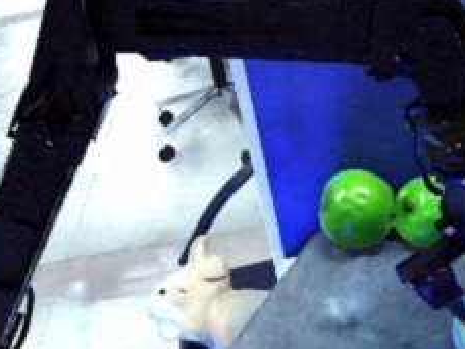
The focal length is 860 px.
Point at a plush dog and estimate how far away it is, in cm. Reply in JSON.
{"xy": [184, 290], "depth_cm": 132.9}
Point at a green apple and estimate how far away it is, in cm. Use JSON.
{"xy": [341, 215], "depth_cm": 88.7}
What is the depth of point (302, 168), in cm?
95.5
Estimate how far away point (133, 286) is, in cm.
248.1
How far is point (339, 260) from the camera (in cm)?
91.5
